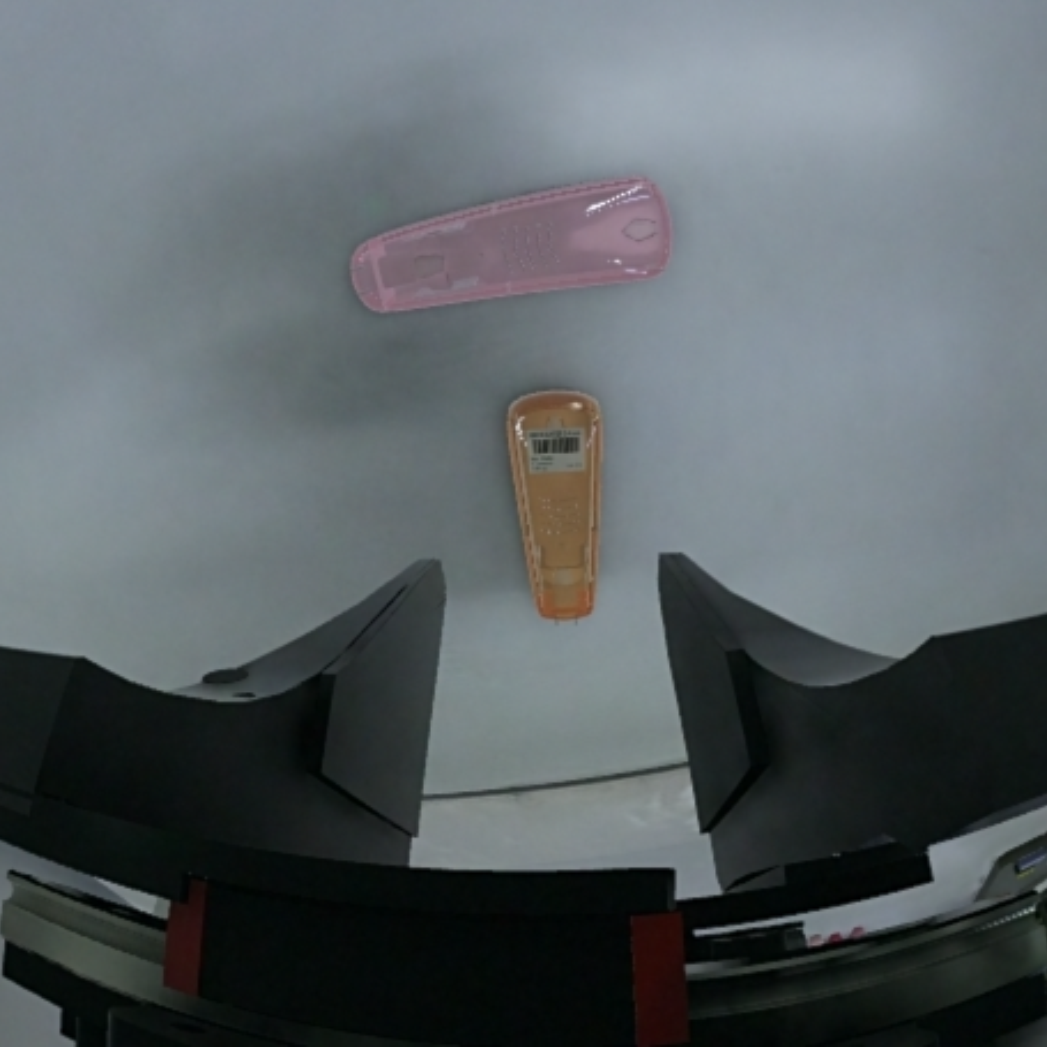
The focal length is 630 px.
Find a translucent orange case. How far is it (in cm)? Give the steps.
Pixel: (567, 535)
Edges: (518, 502), (600, 502)
Apparent size = 600 - 518 = 82 px
Actual size: about 2.6 cm
Depth = focal length * actual size / apparent size = 630 * 2.6 / 82 = 20.0 cm
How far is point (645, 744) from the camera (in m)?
0.29
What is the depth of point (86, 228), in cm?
14.8
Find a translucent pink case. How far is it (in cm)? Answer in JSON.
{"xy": [583, 251], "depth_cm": 15.5}
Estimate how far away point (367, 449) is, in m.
0.20
